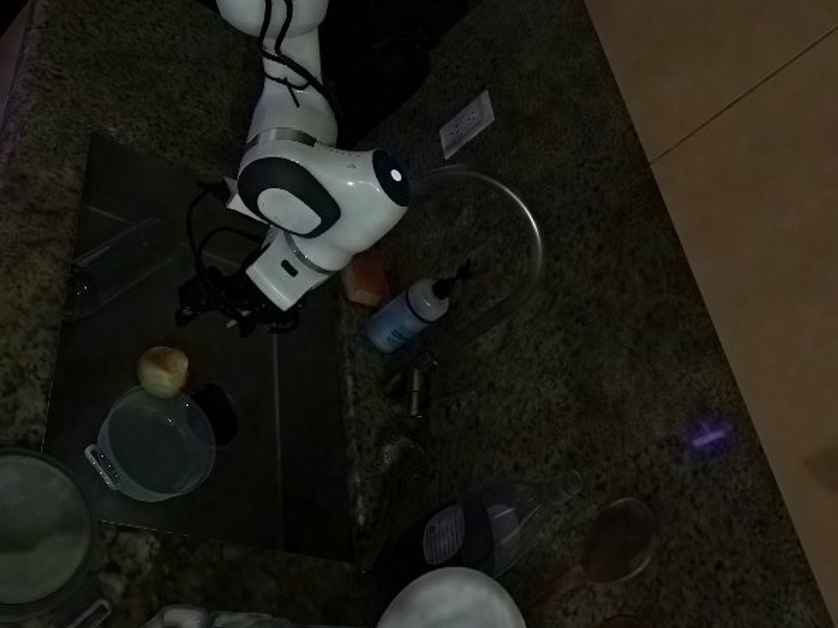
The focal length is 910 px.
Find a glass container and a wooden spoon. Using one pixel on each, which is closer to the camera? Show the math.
Glass container: pixel (153, 468), depth ~ 113.0 cm
Wooden spoon: pixel (623, 538), depth ~ 91.7 cm
Depths: 91.7 < 113.0
Closer: wooden spoon
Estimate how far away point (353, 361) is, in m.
1.27
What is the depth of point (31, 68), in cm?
114.6
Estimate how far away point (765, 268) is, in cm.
64.9
